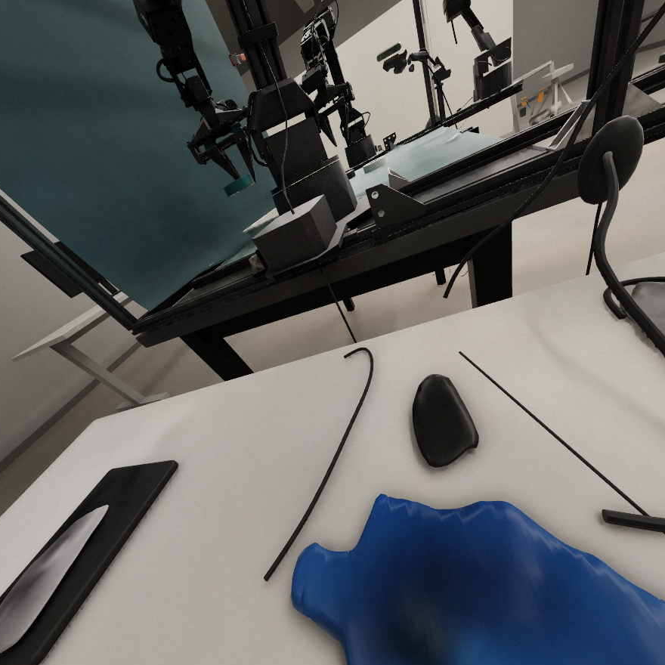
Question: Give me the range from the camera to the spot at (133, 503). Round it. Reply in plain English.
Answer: 17 centimeters, roughly.

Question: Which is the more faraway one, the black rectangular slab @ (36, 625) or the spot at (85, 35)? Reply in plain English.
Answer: That would be the spot at (85, 35).

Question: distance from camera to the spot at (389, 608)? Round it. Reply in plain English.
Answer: The depth is 8 centimeters.

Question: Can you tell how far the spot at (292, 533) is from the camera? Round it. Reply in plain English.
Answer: 12 centimeters or so.

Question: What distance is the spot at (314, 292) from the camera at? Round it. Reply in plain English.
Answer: 46 centimeters.

